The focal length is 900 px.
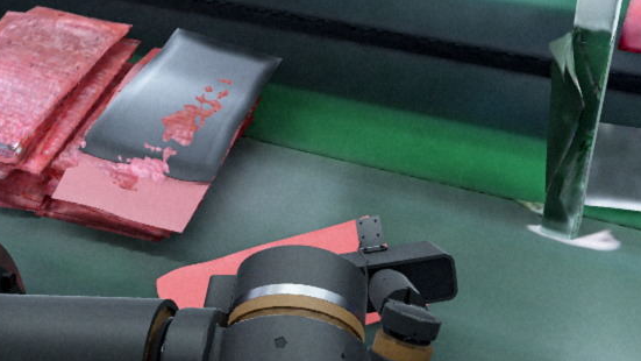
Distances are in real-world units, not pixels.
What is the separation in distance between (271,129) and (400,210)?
0.868ft

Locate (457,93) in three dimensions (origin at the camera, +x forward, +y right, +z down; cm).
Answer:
(139.2, 21.3, -13.5)

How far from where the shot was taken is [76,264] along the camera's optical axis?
3.832ft

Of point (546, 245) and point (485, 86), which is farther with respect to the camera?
point (485, 86)

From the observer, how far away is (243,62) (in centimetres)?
135.1

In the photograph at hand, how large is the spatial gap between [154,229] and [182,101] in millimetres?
209

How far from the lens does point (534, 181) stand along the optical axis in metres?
1.227

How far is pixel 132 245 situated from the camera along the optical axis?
1188 millimetres

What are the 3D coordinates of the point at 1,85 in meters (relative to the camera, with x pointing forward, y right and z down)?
(1.283, -0.452, -0.135)

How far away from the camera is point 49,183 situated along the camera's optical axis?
1.243 metres

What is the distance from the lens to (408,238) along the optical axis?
116.1cm

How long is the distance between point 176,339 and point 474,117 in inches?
36.00

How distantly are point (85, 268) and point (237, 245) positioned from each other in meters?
0.198

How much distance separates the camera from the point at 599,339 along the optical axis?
1016 millimetres

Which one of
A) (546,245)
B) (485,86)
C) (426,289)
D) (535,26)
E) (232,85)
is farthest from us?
(535,26)

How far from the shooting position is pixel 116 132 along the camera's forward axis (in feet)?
4.105

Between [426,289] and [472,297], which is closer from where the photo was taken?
[426,289]

